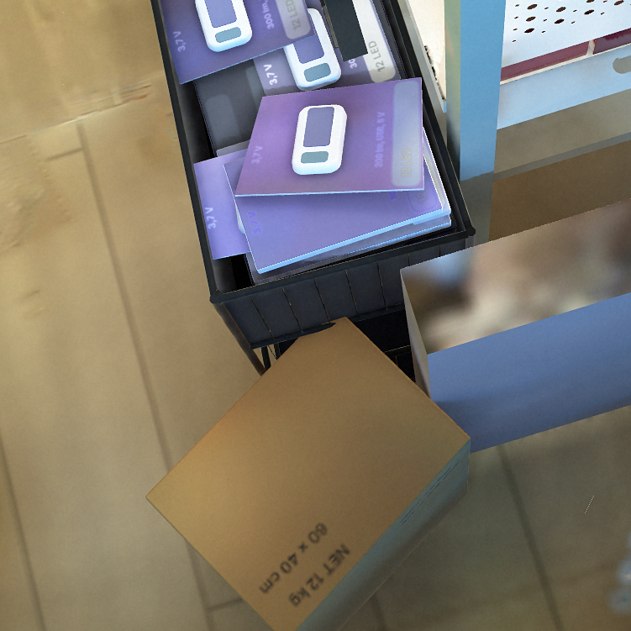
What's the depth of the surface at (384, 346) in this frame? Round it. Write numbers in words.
seven feet

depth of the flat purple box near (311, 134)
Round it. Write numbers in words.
five feet

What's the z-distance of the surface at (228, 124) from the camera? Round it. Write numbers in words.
five feet

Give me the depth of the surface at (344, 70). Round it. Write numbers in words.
five feet

